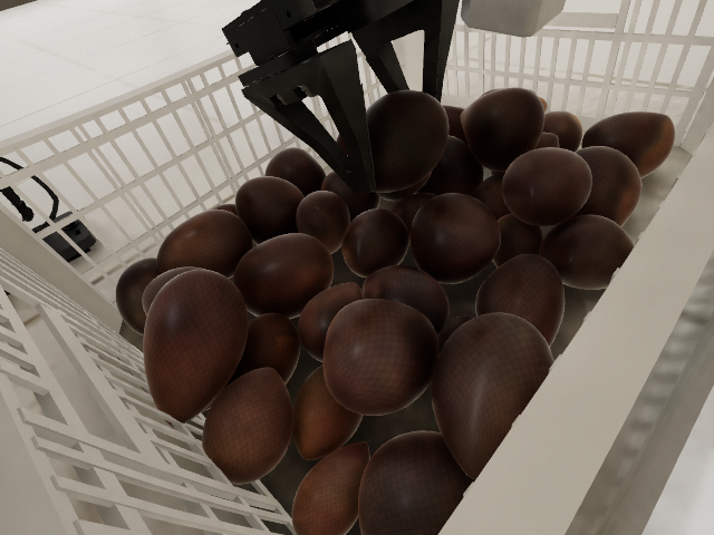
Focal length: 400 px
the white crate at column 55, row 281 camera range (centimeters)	24.5
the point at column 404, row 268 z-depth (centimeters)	23.3
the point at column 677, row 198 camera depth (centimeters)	10.7
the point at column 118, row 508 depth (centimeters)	8.7
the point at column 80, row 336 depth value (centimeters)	18.6
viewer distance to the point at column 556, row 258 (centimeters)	22.1
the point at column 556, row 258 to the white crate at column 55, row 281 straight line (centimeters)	29.9
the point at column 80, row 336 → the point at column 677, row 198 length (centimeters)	23.6
